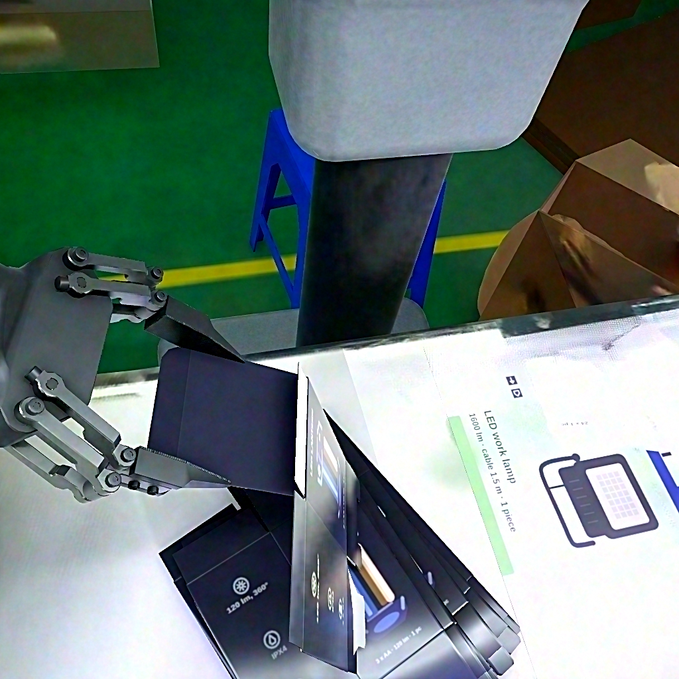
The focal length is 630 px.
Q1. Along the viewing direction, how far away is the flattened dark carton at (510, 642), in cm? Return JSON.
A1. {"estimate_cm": 51.8}

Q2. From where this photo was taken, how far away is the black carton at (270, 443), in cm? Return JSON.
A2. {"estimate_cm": 34.9}

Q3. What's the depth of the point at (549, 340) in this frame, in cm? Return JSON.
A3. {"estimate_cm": 68.8}

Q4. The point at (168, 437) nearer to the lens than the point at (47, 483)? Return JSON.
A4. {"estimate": true}

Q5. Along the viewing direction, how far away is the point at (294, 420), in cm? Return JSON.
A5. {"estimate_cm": 36.4}

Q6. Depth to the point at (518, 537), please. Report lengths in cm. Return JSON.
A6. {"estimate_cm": 57.0}

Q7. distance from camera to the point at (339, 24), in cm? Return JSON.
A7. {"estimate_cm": 40.1}

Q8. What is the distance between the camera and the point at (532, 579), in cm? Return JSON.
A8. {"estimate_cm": 55.2}

